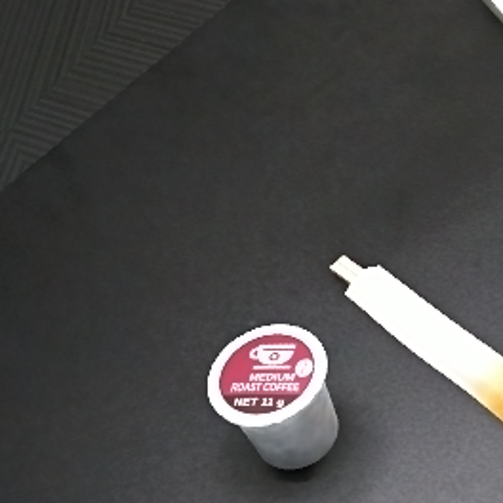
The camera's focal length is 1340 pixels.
[request] Give your best guess for how wide the white coffee pod is. Reply in plain English.
[reply] Best guess: 6.0 centimetres.
[request] Find the depth of the white coffee pod. Reply in plain English.
[reply] I'd estimate 54.6 centimetres.
